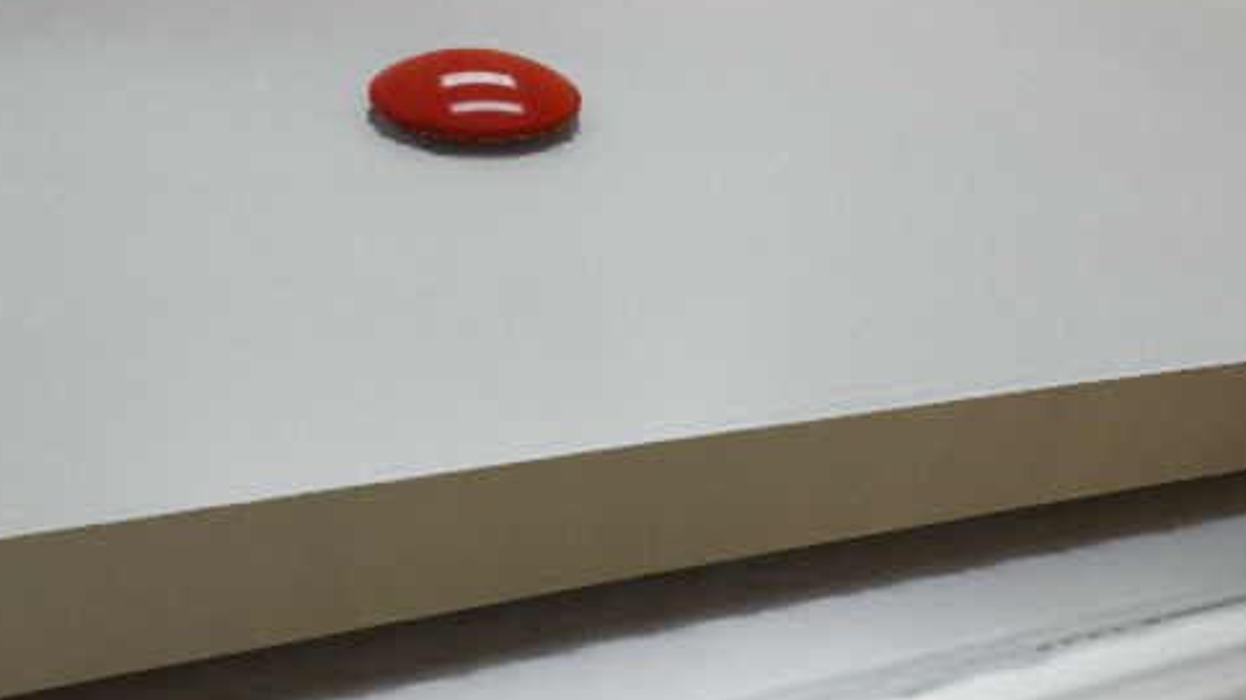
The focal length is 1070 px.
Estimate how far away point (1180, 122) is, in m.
0.23
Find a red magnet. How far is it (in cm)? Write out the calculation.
Location: (451, 89)
Endpoints: (367, 92), (579, 92)
Apparent size = 579 − 367 = 212 px
Actual size ≈ 3.8 cm
Distance from the camera = focal length × actual size / apparent size = 1070 × 3.8 / 212 = 19.2 cm
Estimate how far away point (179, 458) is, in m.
0.11
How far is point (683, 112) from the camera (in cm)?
21.0
